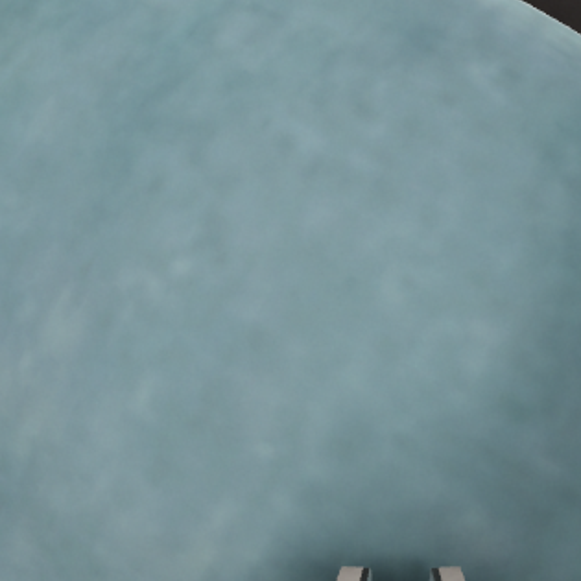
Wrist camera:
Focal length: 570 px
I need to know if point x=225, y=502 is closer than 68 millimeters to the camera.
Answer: Nope.
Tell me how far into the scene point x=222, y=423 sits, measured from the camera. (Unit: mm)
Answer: 138
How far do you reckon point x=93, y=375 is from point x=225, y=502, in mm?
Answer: 49
